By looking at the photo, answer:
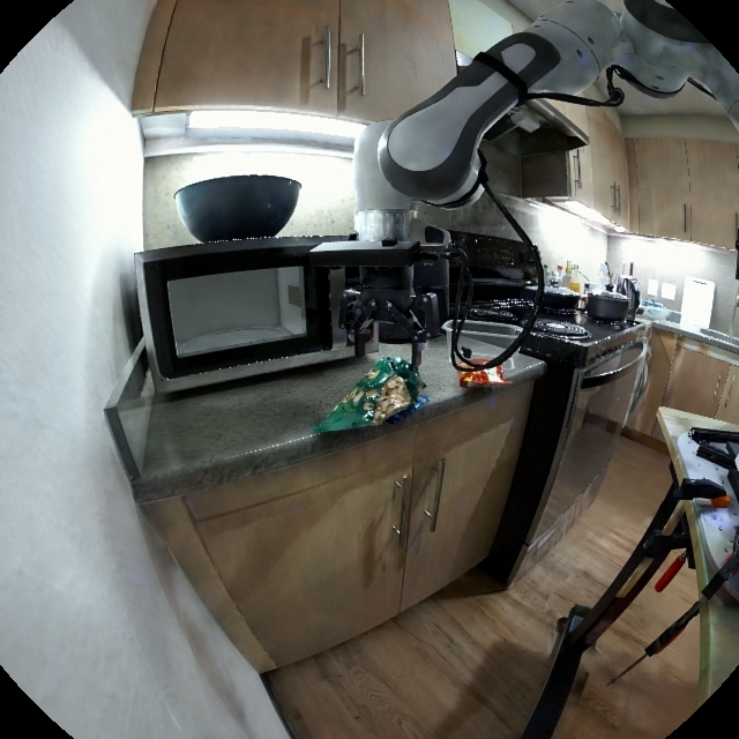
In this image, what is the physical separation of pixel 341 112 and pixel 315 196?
339mm

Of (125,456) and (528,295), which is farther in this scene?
(528,295)

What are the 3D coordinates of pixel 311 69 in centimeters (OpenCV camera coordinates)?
(-13.2, -67.8, 50.8)

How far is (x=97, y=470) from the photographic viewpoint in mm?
223

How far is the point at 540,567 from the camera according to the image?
101.7cm

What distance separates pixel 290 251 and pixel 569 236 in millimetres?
1973

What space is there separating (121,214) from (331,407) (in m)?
0.529

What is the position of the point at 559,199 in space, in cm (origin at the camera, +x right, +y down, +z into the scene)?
(106.1, -95.1, 143.3)

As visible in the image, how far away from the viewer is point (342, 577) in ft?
1.993

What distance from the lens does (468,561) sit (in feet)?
3.034

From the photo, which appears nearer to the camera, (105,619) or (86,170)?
(105,619)

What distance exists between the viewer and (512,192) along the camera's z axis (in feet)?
4.388

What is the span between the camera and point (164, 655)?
0.596 feet

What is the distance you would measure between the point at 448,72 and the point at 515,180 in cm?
82.4

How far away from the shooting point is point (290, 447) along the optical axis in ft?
1.373

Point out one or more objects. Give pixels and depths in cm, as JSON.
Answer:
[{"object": "blue bowl", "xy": [233, 195], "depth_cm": 50.5}, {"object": "oven", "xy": [597, 430], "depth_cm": 87.5}, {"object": "green sachet", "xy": [388, 393], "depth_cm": 45.1}, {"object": "pot", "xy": [605, 312], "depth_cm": 97.7}]

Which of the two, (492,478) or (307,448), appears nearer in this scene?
(307,448)

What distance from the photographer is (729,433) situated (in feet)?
1.120
